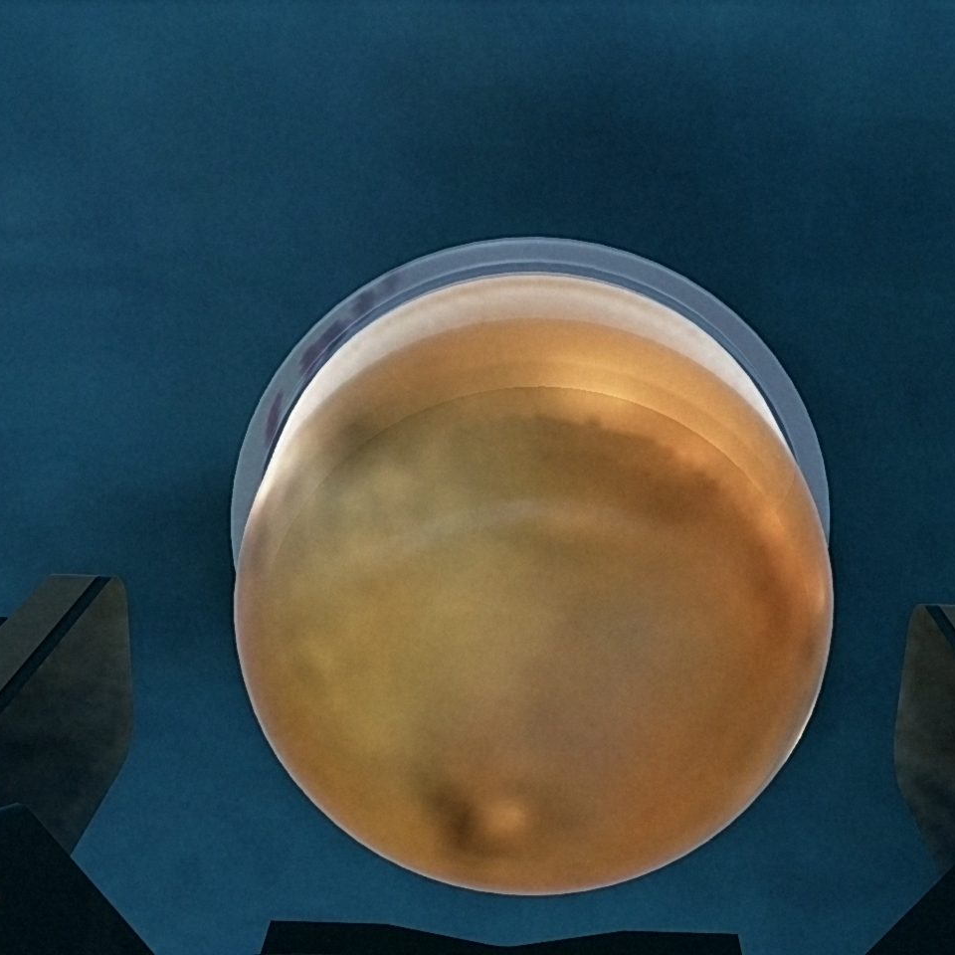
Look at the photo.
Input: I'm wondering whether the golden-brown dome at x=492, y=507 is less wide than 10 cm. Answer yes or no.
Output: Yes.
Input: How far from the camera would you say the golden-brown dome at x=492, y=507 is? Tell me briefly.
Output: Looking through the camera, the golden-brown dome at x=492, y=507 is about 14.5 cm away.
